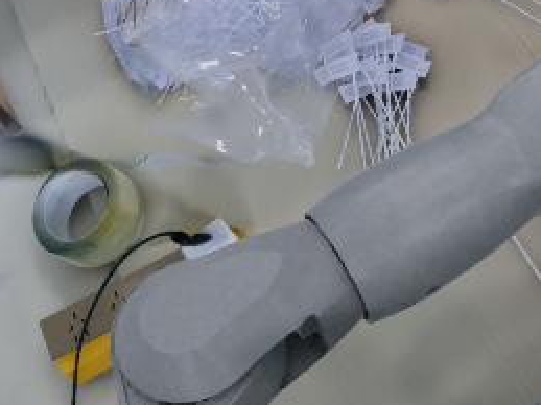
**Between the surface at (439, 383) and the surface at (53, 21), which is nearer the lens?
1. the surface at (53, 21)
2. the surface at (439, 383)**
2

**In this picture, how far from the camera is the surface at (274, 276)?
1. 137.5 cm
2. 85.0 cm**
2

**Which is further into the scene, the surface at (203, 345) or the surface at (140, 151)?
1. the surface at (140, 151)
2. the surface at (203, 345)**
1

